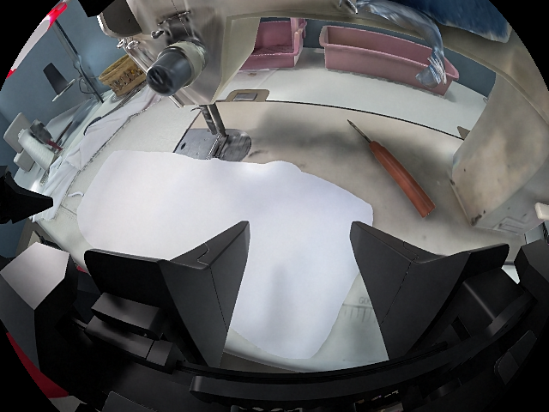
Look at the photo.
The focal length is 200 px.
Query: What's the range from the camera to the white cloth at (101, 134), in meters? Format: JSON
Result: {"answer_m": 0.272}
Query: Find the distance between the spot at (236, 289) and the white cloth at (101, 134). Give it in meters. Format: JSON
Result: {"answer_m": 0.400}
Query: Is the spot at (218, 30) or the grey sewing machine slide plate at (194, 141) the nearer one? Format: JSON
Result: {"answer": "spot at (218, 30)"}
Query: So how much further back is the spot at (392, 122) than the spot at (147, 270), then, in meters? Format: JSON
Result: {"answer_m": 0.179}
